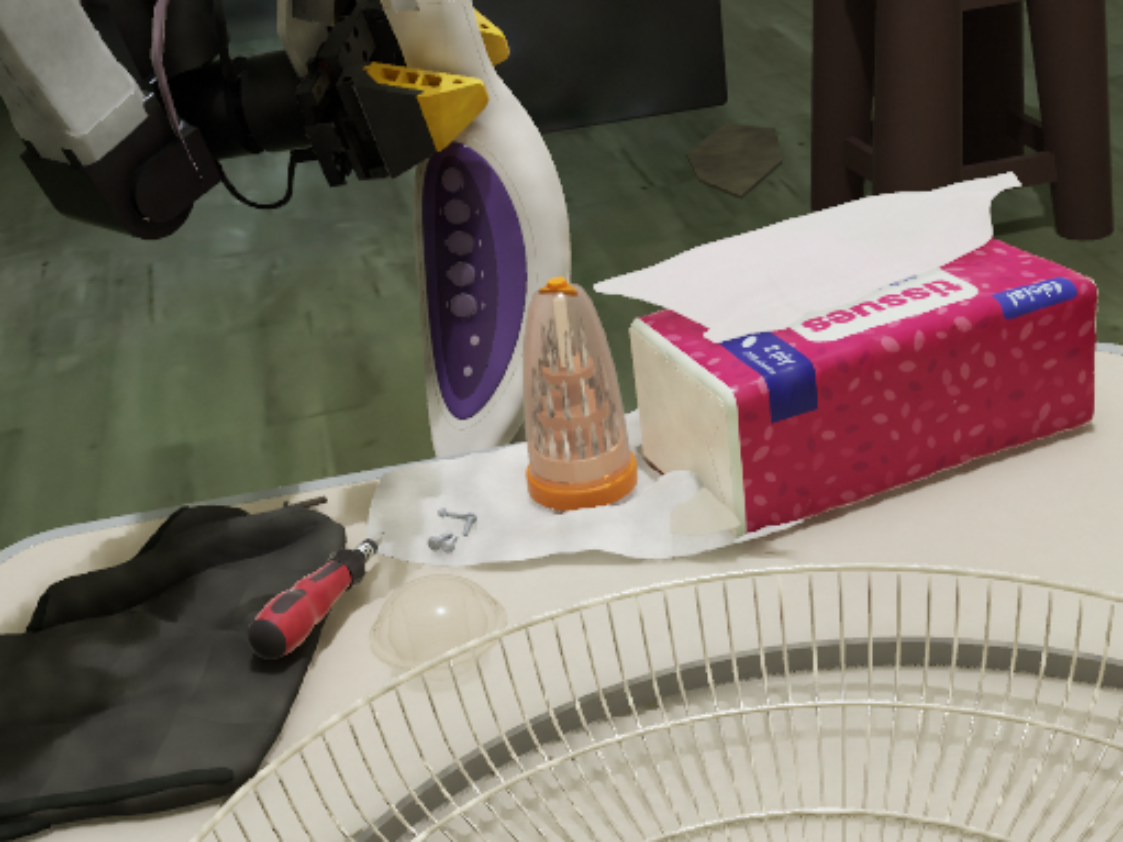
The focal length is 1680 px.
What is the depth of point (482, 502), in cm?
82.4
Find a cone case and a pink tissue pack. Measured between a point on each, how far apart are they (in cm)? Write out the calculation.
Cone case: at (579, 502), depth ≈ 80.5 cm
Pink tissue pack: at (754, 403), depth ≈ 73.5 cm
Gap in the image plane ≈ 8.9 cm
Depth gap = 80.5 − 73.5 = 7.0 cm
Straight-line distance = √(gap in the image plane² + depth gap²) = √(8.9² + 7.0²) = 11.3 cm
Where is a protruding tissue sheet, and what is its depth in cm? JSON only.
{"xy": [754, 262], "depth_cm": 79.6}
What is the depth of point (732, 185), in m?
2.696
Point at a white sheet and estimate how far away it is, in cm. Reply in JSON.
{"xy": [680, 497], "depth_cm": 77.7}
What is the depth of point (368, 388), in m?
2.217
